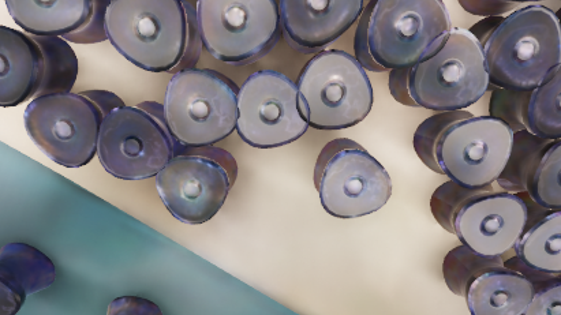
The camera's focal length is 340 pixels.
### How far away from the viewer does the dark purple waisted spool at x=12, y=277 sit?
4.8 in

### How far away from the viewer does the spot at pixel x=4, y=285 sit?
4.7 in

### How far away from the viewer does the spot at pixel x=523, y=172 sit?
4.5 in

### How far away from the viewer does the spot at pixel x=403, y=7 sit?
3.8 in

